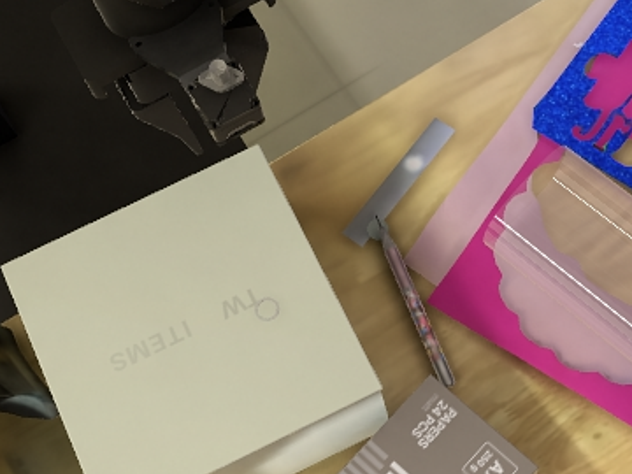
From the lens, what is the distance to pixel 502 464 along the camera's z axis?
2.564 ft

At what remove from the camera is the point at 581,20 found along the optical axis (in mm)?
959

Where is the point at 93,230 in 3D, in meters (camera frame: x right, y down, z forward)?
(-0.147, -0.004, 0.828)

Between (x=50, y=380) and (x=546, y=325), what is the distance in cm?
34.3

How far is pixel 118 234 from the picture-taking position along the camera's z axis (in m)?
0.82

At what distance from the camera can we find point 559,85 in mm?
937

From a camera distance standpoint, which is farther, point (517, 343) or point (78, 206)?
point (78, 206)

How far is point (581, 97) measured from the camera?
93.1 centimetres

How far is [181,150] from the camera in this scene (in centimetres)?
148.9

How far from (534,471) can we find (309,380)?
0.508 feet

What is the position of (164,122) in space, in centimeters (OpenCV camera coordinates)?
(-7.8, -5.9, 64.1)

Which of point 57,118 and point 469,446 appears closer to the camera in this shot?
point 469,446

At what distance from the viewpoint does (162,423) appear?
0.77 metres

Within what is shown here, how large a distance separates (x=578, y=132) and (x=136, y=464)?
1.342 ft

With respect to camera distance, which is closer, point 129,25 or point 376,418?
point 129,25

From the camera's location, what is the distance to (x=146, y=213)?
2.716 feet

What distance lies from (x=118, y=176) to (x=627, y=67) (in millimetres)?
724
